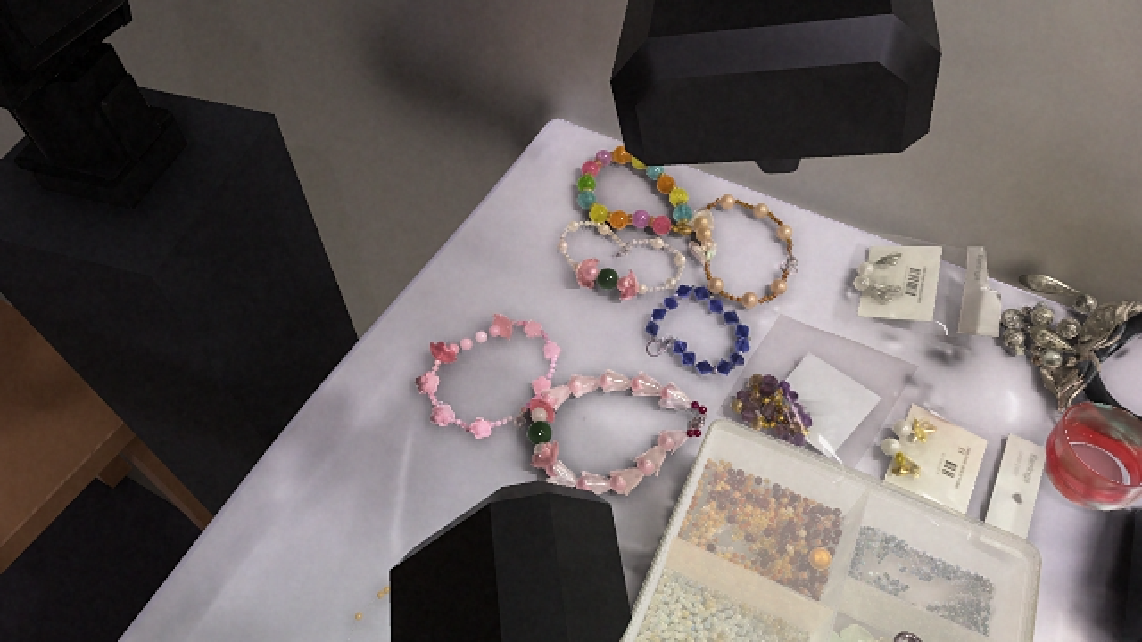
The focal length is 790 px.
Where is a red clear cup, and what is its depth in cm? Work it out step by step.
Pixel: (1076, 482)
Endpoints: (1092, 403), (1092, 509)
Span in pixels = 509 - 403 = 106 px
True span: about 4.8 cm
Depth = focal length * true span / span in pixels = 790 * 4.8 / 106 = 35.8 cm
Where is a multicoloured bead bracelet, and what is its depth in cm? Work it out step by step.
Pixel: (639, 218)
Endpoints: (578, 182), (688, 196)
Span in pixels = sqrt((688 - 578)^2 + (196 - 182)^2) = 111 px
True span: about 6.5 cm
Depth = focal length * true span / span in pixels = 790 * 6.5 / 111 = 46.3 cm
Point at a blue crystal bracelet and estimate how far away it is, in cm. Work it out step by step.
Pixel: (702, 291)
Endpoints: (653, 313), (749, 346)
Span in pixels = sqrt((749 - 653)^2 + (346 - 313)^2) = 102 px
True span: about 5.1 cm
Depth = focal length * true span / span in pixels = 790 * 5.1 / 102 = 39.5 cm
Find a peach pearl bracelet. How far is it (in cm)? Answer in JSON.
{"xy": [702, 218], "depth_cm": 44.1}
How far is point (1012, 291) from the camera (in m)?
0.43
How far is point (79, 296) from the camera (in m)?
0.47
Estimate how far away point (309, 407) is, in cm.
38.0
